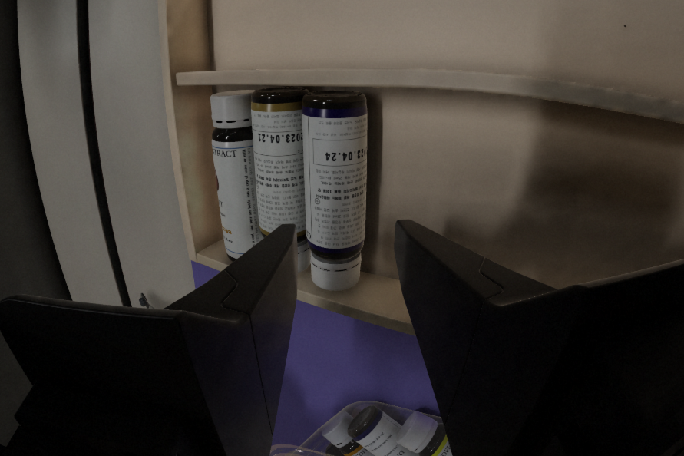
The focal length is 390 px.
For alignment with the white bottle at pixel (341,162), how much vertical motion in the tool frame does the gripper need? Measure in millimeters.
14 mm up

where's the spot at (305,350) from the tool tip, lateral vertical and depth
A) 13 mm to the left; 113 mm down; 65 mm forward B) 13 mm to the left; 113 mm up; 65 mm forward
A

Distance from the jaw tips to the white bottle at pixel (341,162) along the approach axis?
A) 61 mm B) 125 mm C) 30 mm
C

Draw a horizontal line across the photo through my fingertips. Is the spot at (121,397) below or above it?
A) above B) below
B

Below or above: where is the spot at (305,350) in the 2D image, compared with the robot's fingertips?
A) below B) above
A

